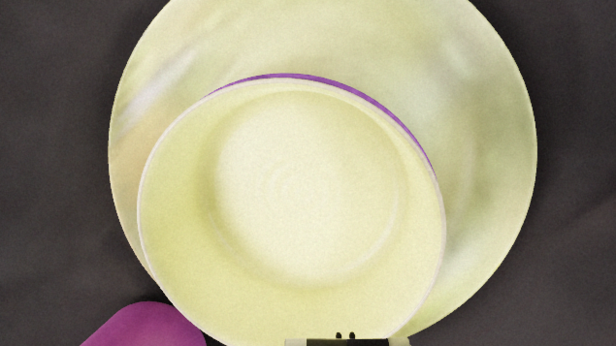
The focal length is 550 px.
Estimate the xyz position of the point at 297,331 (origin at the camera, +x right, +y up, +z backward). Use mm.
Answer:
(-5, -69, -239)

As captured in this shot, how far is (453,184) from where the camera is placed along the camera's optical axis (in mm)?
253

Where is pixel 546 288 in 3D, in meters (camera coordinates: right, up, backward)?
(0.115, -0.056, -0.268)

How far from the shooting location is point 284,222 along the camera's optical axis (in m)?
0.255

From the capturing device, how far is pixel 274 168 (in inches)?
9.72

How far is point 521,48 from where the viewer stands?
0.768 ft

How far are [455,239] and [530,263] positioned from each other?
0.040 meters

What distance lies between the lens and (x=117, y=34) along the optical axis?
0.833 feet

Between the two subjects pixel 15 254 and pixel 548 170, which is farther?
pixel 15 254

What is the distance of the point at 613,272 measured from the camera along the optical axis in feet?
0.855

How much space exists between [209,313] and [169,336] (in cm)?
4.8

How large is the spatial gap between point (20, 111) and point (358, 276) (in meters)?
0.184

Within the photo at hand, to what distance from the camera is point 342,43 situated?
239 millimetres

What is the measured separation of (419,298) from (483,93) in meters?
0.089

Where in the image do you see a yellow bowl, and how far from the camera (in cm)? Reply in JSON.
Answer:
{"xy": [272, 244], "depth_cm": 26.0}

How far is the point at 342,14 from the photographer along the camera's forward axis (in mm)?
234

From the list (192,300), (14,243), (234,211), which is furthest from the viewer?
(14,243)

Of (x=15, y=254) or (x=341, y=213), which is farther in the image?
(x=15, y=254)
